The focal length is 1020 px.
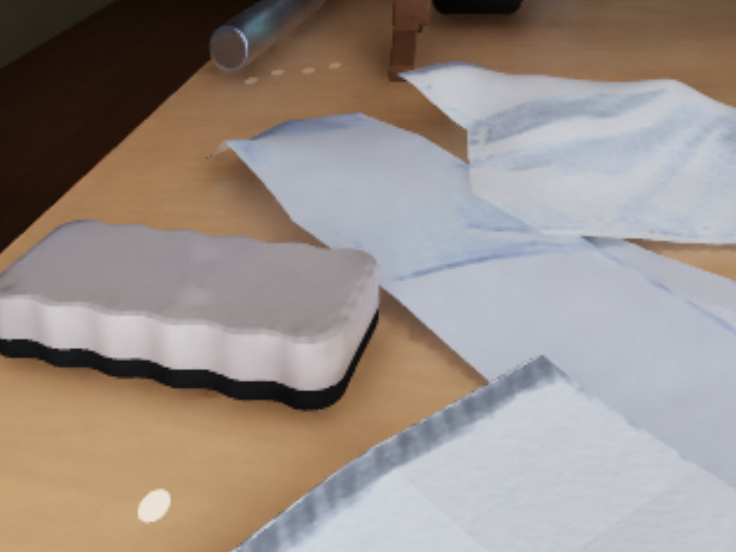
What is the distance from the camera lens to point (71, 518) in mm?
222

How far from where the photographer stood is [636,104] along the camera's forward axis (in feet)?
1.362

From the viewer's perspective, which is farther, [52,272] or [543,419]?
[52,272]

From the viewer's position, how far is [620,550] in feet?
0.593

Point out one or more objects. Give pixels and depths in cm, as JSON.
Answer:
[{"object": "crumpled paper", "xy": [711, 167], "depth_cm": 38.9}]

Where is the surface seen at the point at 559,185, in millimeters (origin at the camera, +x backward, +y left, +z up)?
(-369, -63, 31)

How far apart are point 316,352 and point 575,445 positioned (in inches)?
2.87

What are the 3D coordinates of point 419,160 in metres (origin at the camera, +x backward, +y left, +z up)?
(-0.384, -0.017, 0.042)

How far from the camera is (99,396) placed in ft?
0.870

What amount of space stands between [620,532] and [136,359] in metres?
0.134

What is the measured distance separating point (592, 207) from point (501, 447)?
173 mm

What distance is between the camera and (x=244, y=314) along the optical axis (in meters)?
0.265

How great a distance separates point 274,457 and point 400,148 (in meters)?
0.176

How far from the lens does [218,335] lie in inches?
10.17

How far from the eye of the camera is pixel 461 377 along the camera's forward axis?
279mm

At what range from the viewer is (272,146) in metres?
0.383
